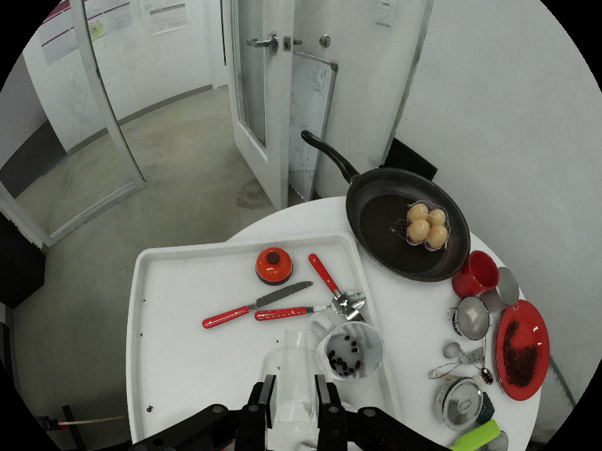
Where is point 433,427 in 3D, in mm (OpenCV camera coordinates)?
(237, 362, 238)

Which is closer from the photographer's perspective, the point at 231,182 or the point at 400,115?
the point at 400,115

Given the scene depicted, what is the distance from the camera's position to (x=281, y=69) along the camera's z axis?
68.8 centimetres

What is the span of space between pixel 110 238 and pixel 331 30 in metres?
1.829

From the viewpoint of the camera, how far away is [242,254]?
0.430 meters

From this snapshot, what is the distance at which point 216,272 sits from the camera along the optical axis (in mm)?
406

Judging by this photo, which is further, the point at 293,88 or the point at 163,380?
the point at 293,88

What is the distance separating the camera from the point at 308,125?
1109mm

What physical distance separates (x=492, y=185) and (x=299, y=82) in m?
0.981

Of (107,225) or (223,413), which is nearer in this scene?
(223,413)

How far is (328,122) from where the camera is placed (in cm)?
101.3

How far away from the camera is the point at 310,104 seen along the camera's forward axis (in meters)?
1.019

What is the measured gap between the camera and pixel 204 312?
0.357m

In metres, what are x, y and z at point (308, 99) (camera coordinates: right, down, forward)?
(0.037, -0.630, 1.007)

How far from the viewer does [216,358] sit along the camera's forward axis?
311mm

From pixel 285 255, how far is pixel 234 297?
0.120 m

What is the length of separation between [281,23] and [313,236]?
2.349 feet
